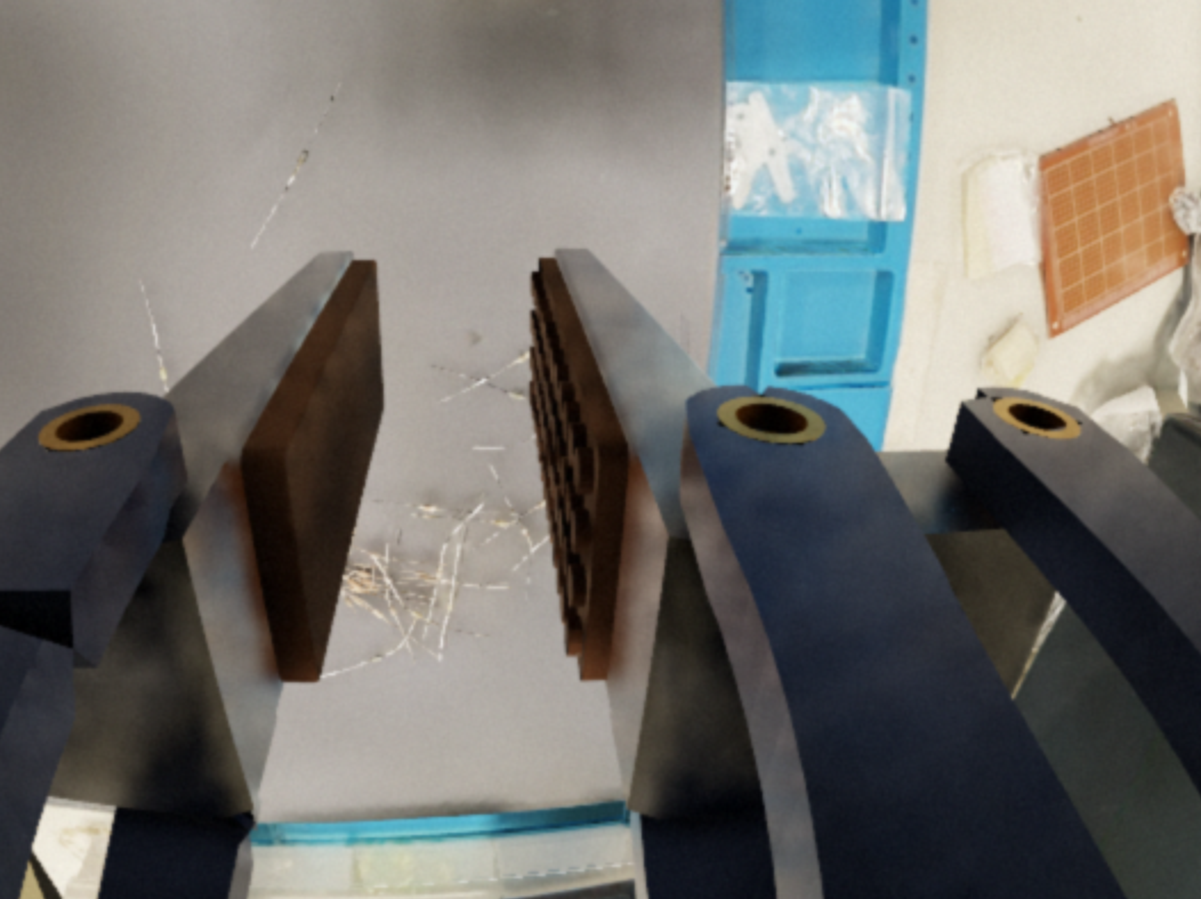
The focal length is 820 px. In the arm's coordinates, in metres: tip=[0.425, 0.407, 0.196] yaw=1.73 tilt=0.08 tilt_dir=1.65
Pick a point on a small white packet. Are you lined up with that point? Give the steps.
Small white packet: pixel (998, 217)
Spot straight below the gripper: (429, 185)
Gap right in the image ≈ 0.191 m
Gap up in the image ≈ -0.004 m
Image right, in the arm's axes = (cos(yaw), sin(yaw)) = (cos(1.73), sin(1.73)) = (-0.159, 0.987)
Image up, in the arm's axes = (-sin(yaw), cos(yaw)) = (-0.987, -0.159)
Move = gap right × image right + gap up × image up = 0.191 × (-0.159, 0.987) + (-0.004) × (-0.987, -0.159) = (-0.026, 0.189) m
Goal = tip + move = (0.425, 0.407) + (-0.026, 0.189) = (0.399, 0.596) m
Distance to move = √((-0.026)² + 0.189²) = 0.191 m
Lined up (within 0.02 m)? 0.191 ≥ 0.02, so no
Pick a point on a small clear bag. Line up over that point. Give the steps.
Small clear bag: pixel (804, 126)
Spot straight below the gripper: (429, 185)
Gap right in the image ≈ 0.109 m
Gap up in the image ≈ 0.020 m
Image right, in the arm's axes = (cos(yaw), sin(yaw)) = (cos(1.73), sin(1.73)) = (-0.159, 0.987)
Image up, in the arm's axes = (-sin(yaw), cos(yaw)) = (-0.987, -0.159)
Move = gap right × image right + gap up × image up = 0.109 × (-0.159, 0.987) + 0.020 × (-0.987, -0.159) = (-0.037, 0.104) m
Goal = tip + move = (0.425, 0.407) + (-0.037, 0.104) = (0.388, 0.511) m
Distance to move = √((-0.037)² + 0.104²) = 0.110 m
Already lined up (within 0.02 m)? 0.110 ≥ 0.02, so no
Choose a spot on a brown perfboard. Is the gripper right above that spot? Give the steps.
Brown perfboard: pixel (1101, 199)
Spot straight below the gripper: (429, 185)
Gap right in the image ≈ 0.246 m
Gap up in the image ≈ 0.007 m
Image right, in the arm's axes = (cos(yaw), sin(yaw)) = (cos(1.73), sin(1.73)) = (-0.159, 0.987)
Image up, in the arm's axes = (-sin(yaw), cos(yaw)) = (-0.987, -0.159)
Move = gap right × image right + gap up × image up = 0.246 × (-0.159, 0.987) + 0.007 × (-0.987, -0.159) = (-0.046, 0.242) m
Goal = tip + move = (0.425, 0.407) + (-0.046, 0.242) = (0.379, 0.649) m
Distance to move = √((-0.046)² + 0.242²) = 0.246 m
Lined up (within 0.02 m)? 0.246 ≥ 0.02, so no
